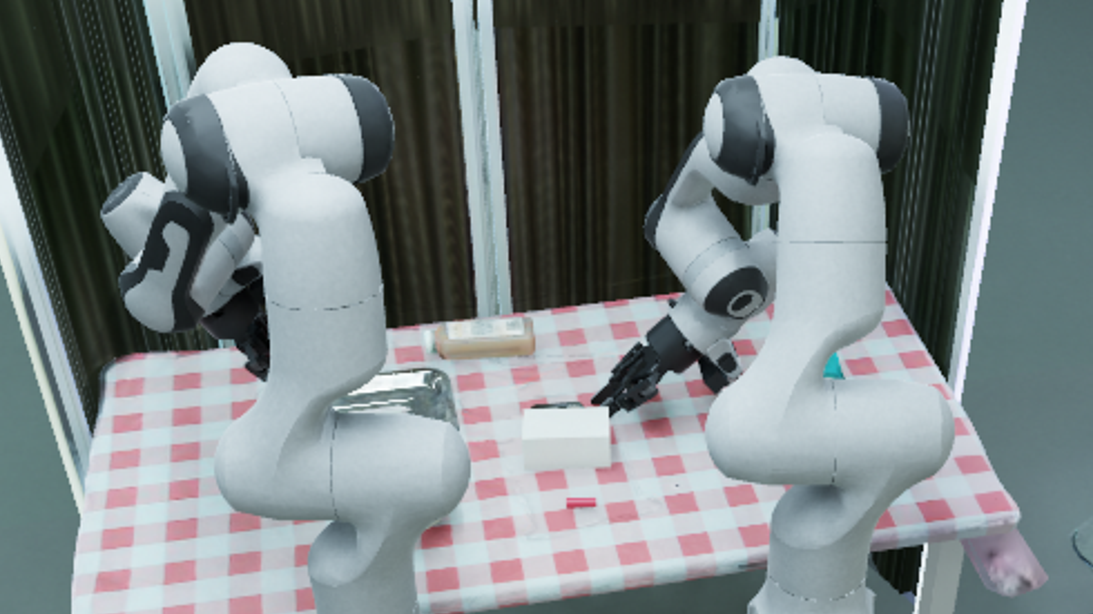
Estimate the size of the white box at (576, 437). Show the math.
Physical span ≈ 11.5 cm
Edge pixels: (522, 439), (608, 437)
Span in the image = √((608 - 522)² + (439 - 437)²) = 86 px
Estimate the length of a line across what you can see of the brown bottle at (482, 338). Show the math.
Physical span ≈ 14.5 cm
Edge pixels: (435, 341), (535, 335)
Span in the image = √((535 - 435)² + (341 - 335)²) = 100 px
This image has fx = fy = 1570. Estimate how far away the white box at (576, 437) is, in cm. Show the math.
Depth = focal length × physical span / span in the image = 1570 × 11.5 / 86 = 209.9 cm
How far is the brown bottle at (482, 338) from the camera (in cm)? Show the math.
Depth = focal length × physical span / span in the image = 1570 × 14.5 / 100 = 227.7 cm
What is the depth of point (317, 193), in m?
1.427
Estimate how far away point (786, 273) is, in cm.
158.5
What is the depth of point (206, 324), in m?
1.967
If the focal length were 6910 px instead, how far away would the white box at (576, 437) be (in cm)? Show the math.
Depth = focal length × physical span / span in the image = 6910 × 11.5 / 86 = 924.0 cm
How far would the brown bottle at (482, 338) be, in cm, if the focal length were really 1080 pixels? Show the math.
Depth = focal length × physical span / span in the image = 1080 × 14.5 / 100 = 156.6 cm
